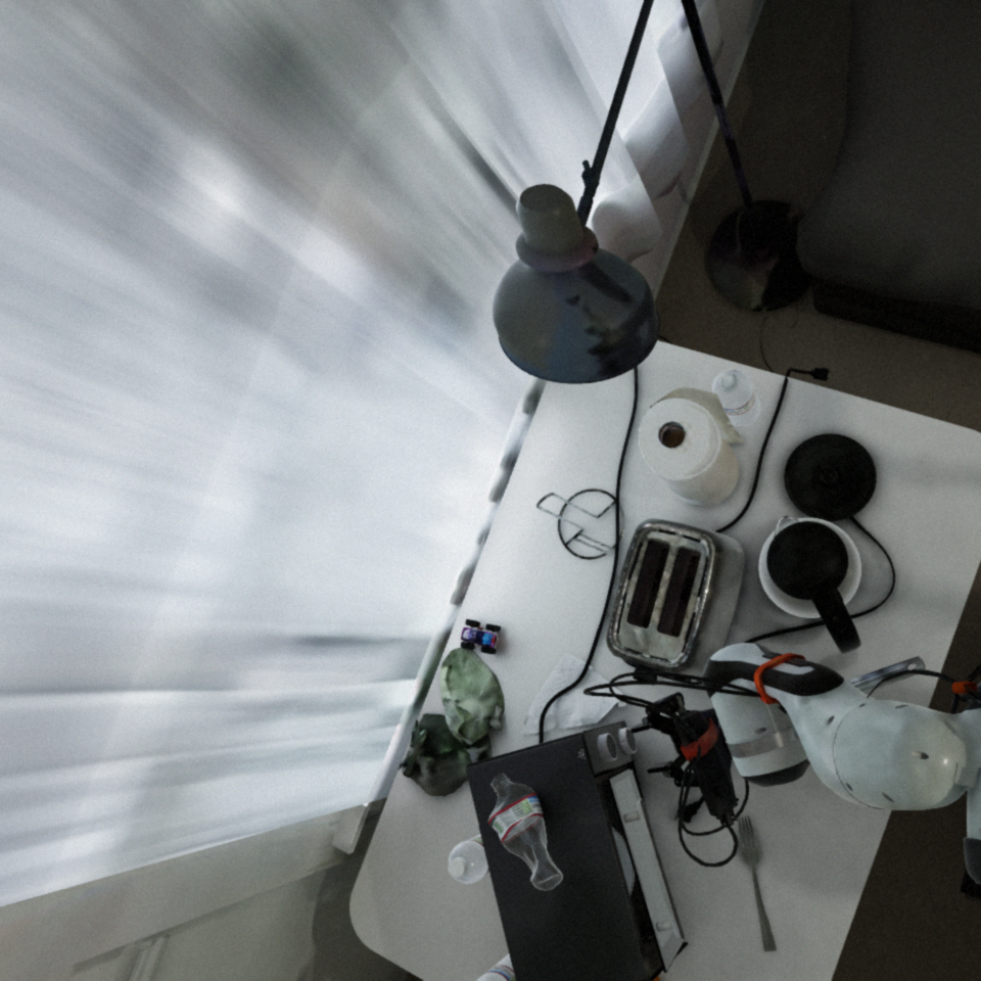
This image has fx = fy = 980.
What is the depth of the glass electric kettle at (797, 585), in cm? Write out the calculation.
Actual size ≈ 14.4 cm
Opposite edges: (762, 585), (858, 585)
Apparent size = 858 − 762 = 96 px
Distance from the camera = focal length × actual size / apparent size = 980 × 14.4 / 96 = 147.0 cm
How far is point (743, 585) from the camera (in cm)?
164.0
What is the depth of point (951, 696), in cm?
219.0
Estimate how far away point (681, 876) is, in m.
1.593
